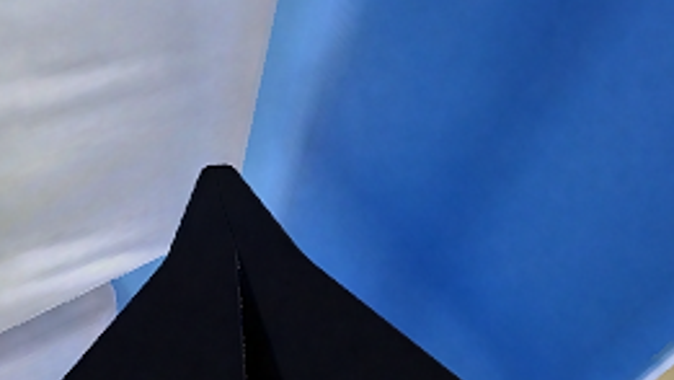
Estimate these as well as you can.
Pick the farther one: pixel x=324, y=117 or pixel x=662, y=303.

pixel x=324, y=117

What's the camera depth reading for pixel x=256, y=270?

around 8.8 cm

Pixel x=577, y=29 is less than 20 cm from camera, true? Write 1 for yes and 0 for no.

1

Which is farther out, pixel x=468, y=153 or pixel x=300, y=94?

pixel x=300, y=94

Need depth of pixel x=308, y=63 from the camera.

around 12.2 cm

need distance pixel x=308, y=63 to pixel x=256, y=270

around 4.3 cm

